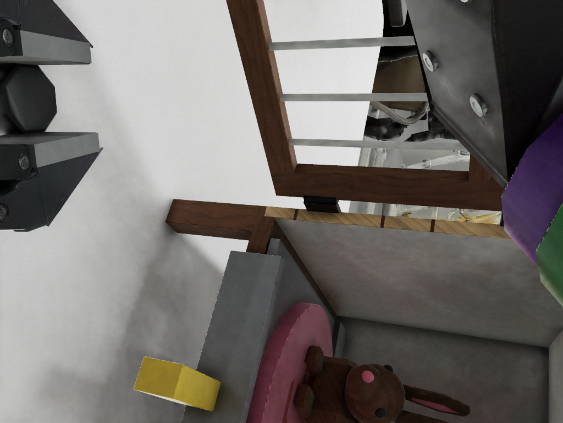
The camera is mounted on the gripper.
**For the rabbit at <363, 399>, give the up-or-down offset from the gripper's boresight in the wrist image.**
That's 14.0 cm down, gripper frame.

**What lateral offset separates the rabbit at <363, 399> from the gripper's fingertips?**
Around 10.7 cm right.

**How much more forward travel do the fingers need to be level with the rabbit at <363, 399>?**
5.6 cm in the pointing direction.

